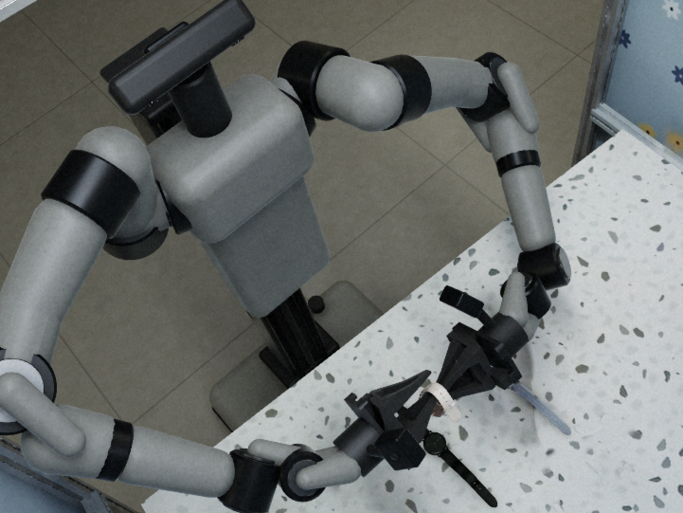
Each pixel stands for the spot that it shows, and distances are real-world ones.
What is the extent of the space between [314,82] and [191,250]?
1.46m

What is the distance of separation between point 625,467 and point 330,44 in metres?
1.95

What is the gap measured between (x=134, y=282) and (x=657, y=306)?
5.153ft

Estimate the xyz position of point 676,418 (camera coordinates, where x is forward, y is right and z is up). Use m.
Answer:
(1.160, 0.505, -0.244)

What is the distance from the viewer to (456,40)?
8.615ft

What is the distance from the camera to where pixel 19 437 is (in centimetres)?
213.7

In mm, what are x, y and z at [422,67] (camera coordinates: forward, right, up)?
(987, 103, 241)

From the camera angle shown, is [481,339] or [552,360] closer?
[481,339]

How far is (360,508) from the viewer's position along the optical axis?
1.17m

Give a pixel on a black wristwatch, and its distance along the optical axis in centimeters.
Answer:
(430, 438), 119.7 centimeters

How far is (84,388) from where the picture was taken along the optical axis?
2182 millimetres

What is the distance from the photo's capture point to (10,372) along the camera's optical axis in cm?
75.9

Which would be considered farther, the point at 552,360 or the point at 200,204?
the point at 552,360

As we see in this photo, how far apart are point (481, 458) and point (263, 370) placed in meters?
0.84

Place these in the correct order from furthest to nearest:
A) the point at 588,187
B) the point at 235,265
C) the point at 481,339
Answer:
the point at 588,187 > the point at 235,265 > the point at 481,339

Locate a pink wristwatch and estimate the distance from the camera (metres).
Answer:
(431, 388), 0.956 metres

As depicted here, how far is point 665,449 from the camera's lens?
1140 mm

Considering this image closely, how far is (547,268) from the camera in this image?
108.0cm

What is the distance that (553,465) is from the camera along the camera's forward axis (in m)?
1.16

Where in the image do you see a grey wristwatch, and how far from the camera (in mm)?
(548, 412), 1184 mm
